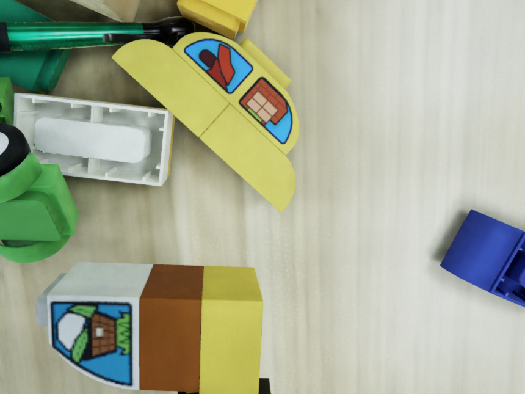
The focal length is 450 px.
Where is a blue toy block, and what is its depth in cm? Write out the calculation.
Location: (491, 268)
Opposite edges: (481, 288), (508, 224)
Apparent size = sqrt((508 - 481)^2 + (288 - 224)^2) = 69 px
True size: about 3.2 cm
Depth = focal length * true size / apparent size = 450 * 3.2 / 69 = 20.9 cm
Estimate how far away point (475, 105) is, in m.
0.214
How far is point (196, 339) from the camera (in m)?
0.141
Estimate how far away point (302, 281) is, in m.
0.234
